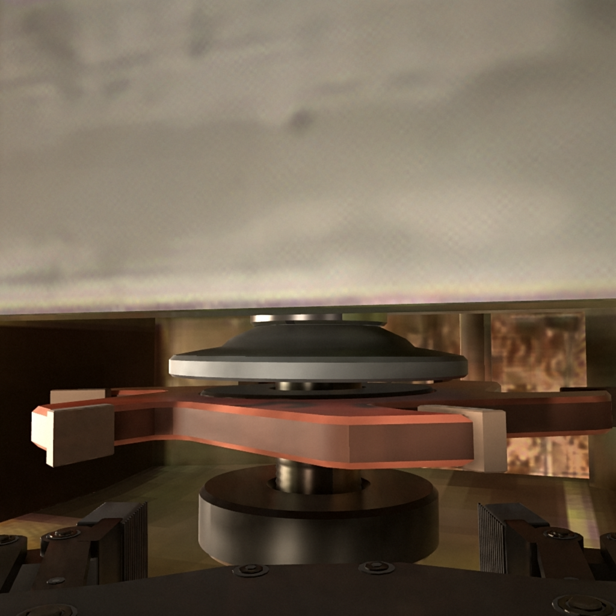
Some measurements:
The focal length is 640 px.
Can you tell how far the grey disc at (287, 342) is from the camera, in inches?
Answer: about 6.4 inches
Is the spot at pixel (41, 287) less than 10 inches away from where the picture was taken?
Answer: yes
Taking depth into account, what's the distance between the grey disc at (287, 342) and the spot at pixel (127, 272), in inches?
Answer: about 1.7 inches
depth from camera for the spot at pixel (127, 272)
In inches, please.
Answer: about 5.9 inches
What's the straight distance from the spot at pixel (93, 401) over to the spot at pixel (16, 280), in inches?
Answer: about 1.5 inches
